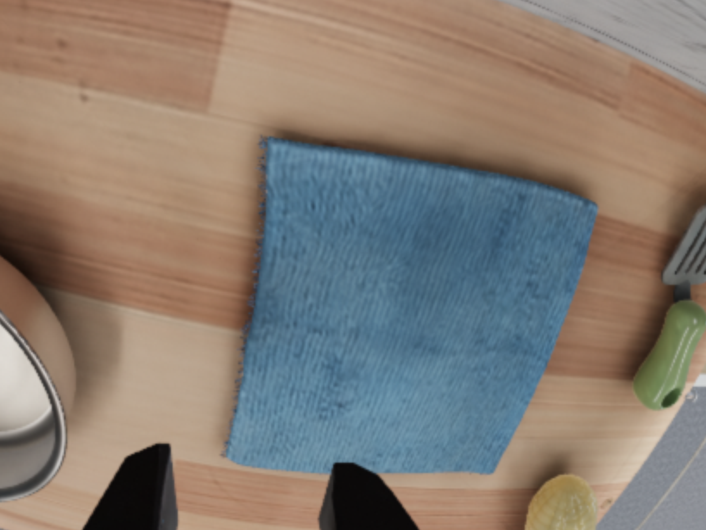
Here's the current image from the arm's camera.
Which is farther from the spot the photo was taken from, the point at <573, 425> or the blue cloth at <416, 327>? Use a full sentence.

Of the point at <573, 425> and the blue cloth at <416, 327>, the one farther from the camera is the point at <573, 425>.

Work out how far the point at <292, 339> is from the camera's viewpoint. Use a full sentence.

The range from the camera to the point at <292, 339> is 15.4 cm.

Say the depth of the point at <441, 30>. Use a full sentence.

The camera is separated from the point at <441, 30> by 13.0 cm.

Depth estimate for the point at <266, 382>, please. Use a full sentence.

Seen from the camera, the point at <266, 382> lies at a depth of 15.9 cm.

